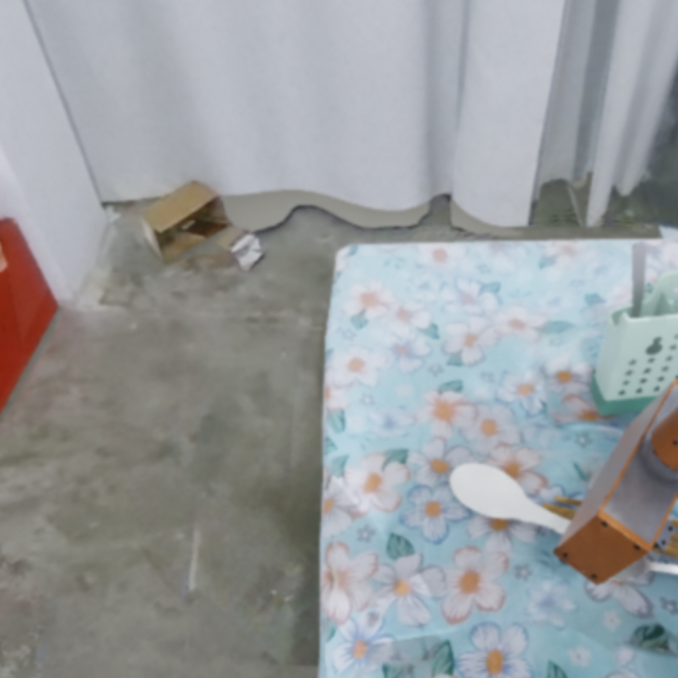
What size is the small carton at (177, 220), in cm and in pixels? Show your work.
Real size ~ 21.0 cm
Edges: (147, 238), (221, 196)
Apparent size = sqrt((221 - 147)**2 + (238 - 196)**2) = 85 px
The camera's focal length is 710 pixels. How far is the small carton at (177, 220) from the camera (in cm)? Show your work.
Distance = focal length * real size / apparent size = 710 * 21.0 / 85 = 175.4 cm
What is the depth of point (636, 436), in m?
0.565
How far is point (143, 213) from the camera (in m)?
1.722
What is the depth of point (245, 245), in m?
1.740
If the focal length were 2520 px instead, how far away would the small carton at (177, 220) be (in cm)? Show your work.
Distance = focal length * real size / apparent size = 2520 * 21.0 / 85 = 622.6 cm
